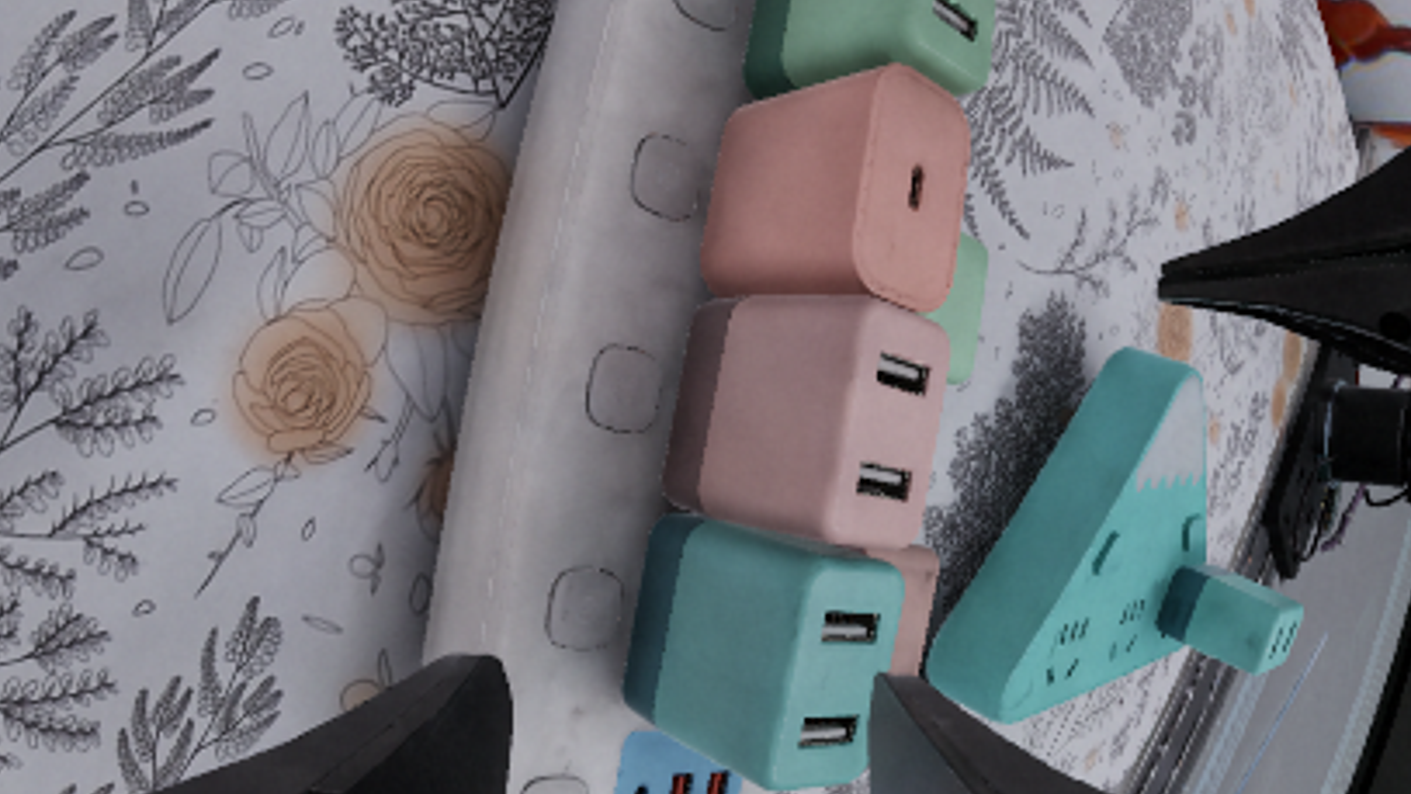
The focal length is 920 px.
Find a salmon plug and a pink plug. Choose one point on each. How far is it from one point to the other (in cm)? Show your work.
Salmon plug: at (802, 188), depth: about 15.7 cm
Pink plug: at (851, 435), depth: about 14.3 cm
Offset across the image: about 4.3 cm
Depth offset = 15.7 - 14.3 = 1.4 cm
Total distance = sqrt(offset across the image^2 + depth offset^2) = sqrt(4.3^2 + 1.4^2) = 4.5 cm
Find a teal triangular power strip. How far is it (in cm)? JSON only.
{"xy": [1111, 546], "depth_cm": 26.5}
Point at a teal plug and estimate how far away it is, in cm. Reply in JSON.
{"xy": [1222, 622], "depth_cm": 28.8}
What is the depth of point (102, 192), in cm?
13.6
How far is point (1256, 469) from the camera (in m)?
0.454
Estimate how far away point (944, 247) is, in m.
0.160
